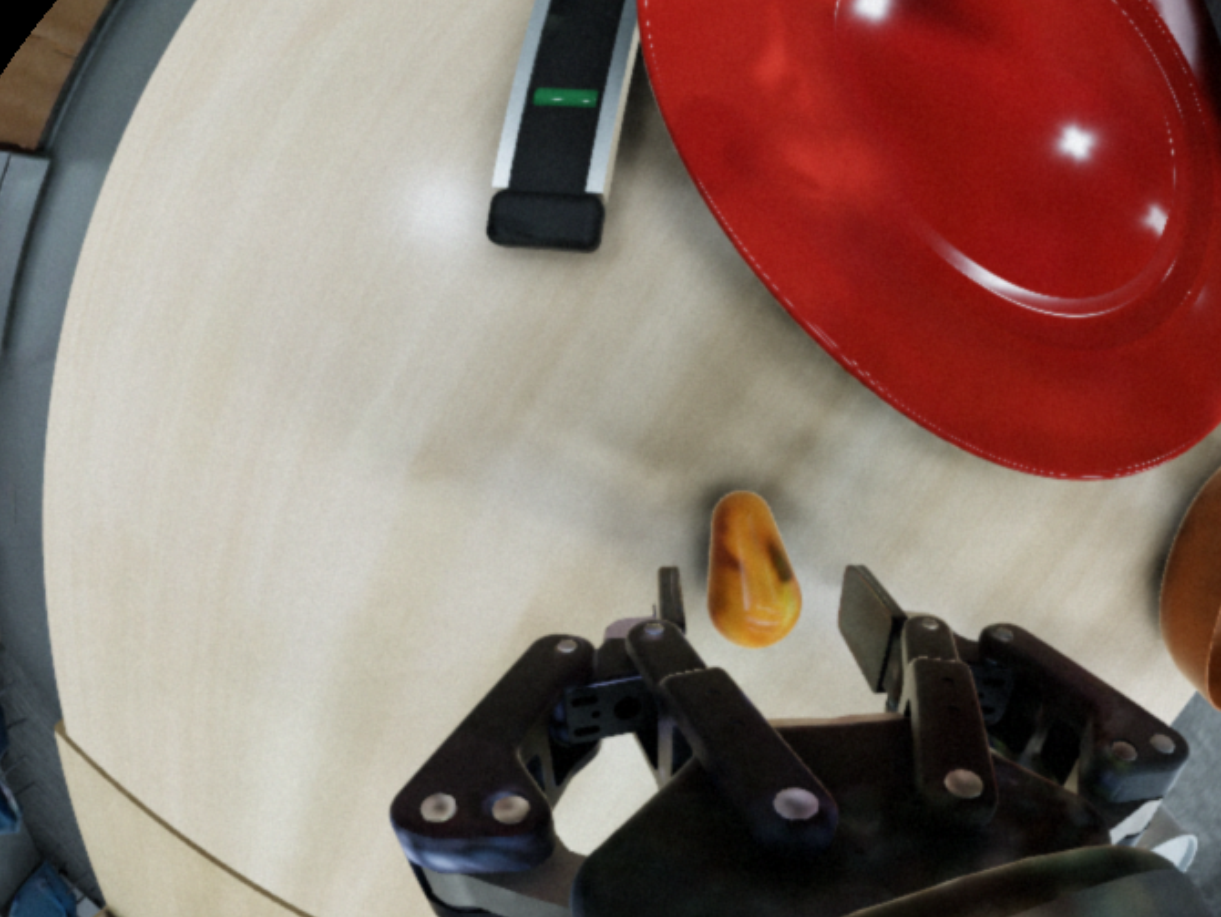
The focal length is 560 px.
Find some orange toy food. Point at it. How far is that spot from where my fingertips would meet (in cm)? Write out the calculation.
Where the fingertips would meet: pixel (761, 591), depth ~ 16.7 cm
Orange toy food: pixel (748, 567), depth ~ 15.4 cm
Forward = object depth - fingertip depth = 15.4 - 16.7 = -1.3 cm
Right of the fingertips ~ -0.6 cm
Down from the fingertips ~ -0.8 cm
Distance = sqrt(forward**2 + right**2 + down**2) = sqrt((-1.3)**2 + (-0.6)**2 + (-0.8)**2) = 1.6 cm
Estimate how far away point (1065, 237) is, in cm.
13.8
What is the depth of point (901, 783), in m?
0.077
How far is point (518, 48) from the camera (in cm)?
12.2
